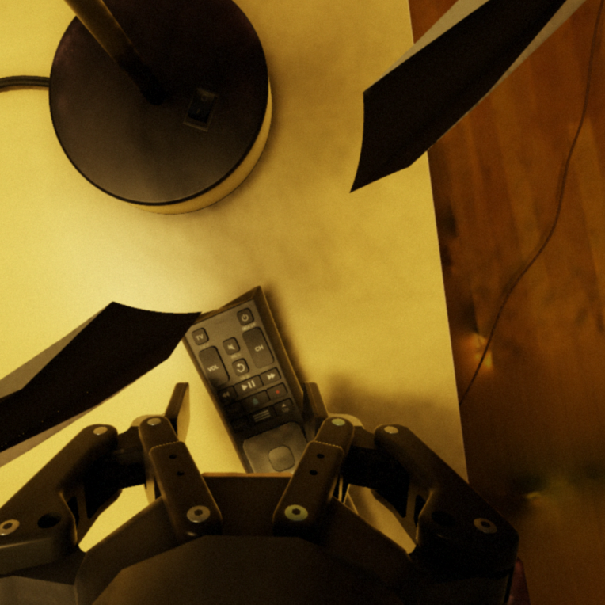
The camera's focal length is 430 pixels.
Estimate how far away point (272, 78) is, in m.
0.244
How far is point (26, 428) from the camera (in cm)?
1.9
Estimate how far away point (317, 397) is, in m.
0.188
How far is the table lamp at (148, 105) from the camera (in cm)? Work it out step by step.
Real size ≈ 11.9 cm
Edge pixels: (49, 105), (272, 105)
Size in the image = 272 − 49 = 223 px
Distance = focal length × real size / size in the image = 430 × 11.9 / 223 = 22.9 cm
